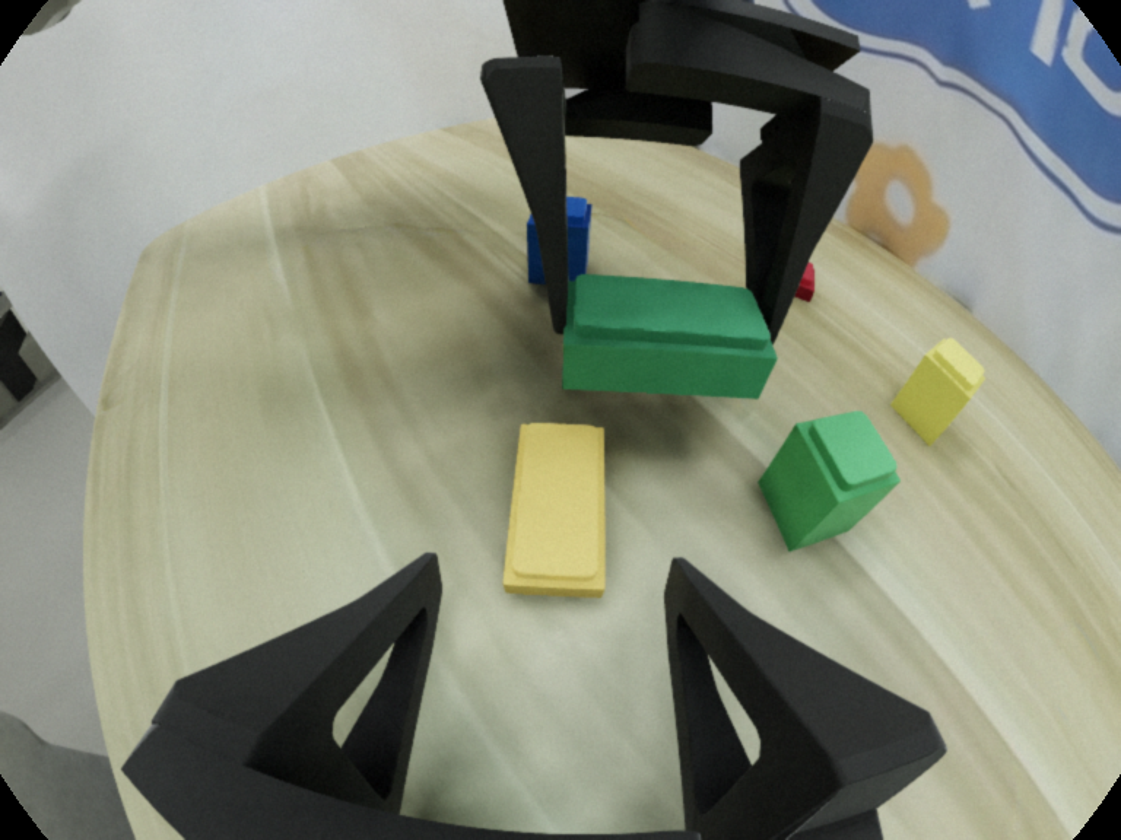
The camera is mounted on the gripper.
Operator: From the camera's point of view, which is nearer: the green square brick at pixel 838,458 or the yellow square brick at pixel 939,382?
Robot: green square brick
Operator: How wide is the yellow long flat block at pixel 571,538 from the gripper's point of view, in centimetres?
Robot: 3.1
